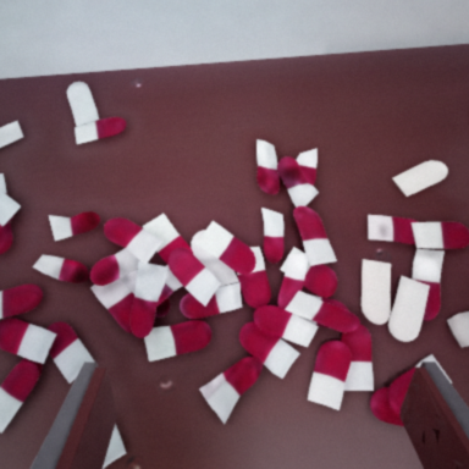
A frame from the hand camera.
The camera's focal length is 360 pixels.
The spot at pixel column 283, row 117, left or right of the fingertips, and how much (cm)? Number only. Count right as positive.
5
in my own camera frame should I move up or down so I'm pointing straight at the spot at pixel column 283, row 117
up
How far the fingers are from the spot at pixel column 221, row 349 (cm)? Number only.
19
In this image, is the spot at pixel column 250, row 330 less than 10 cm from the tips of the fingers?
no
